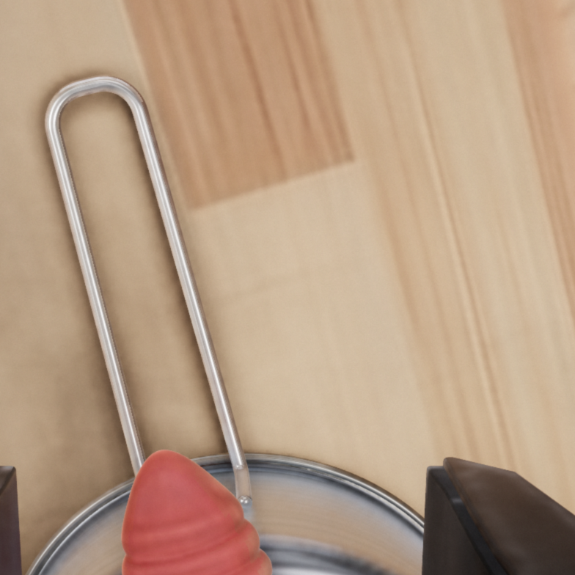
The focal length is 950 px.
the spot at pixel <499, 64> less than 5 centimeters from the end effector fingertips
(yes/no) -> no
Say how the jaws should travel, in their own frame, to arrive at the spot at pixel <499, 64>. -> right by 4.9 centimeters / up by 6.0 centimeters / forward by 5.7 centimeters
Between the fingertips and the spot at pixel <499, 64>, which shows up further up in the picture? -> the spot at pixel <499, 64>
